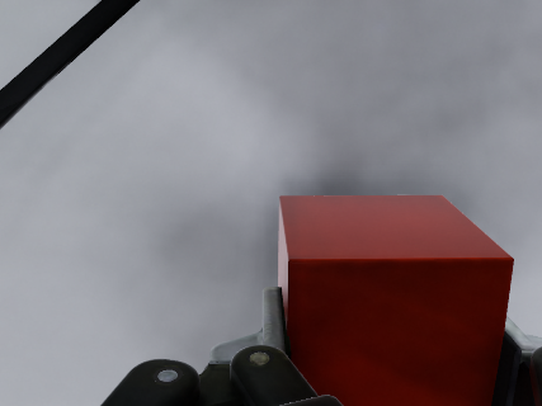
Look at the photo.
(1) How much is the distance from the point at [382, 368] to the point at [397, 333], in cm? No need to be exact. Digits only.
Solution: 1
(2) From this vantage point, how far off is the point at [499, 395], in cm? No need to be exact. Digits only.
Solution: 14
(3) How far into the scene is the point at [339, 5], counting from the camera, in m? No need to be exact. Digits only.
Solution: 0.18
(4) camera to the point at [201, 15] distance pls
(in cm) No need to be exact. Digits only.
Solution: 18
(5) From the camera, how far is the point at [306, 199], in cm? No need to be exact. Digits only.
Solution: 17
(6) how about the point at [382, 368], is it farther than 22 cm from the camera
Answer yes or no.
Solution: no
